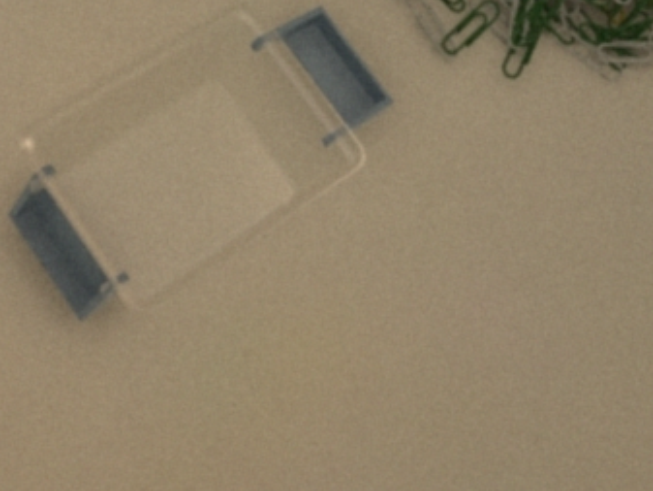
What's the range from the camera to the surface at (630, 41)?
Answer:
345 mm.
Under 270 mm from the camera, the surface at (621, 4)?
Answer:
No.
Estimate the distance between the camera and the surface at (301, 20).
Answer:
277 mm.
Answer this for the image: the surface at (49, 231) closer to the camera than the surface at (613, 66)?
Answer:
Yes.
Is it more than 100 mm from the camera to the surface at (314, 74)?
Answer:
Yes.
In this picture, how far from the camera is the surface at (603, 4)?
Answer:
338 mm.
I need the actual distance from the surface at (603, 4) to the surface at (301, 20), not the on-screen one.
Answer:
123 mm.
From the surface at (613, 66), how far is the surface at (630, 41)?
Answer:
11 mm.
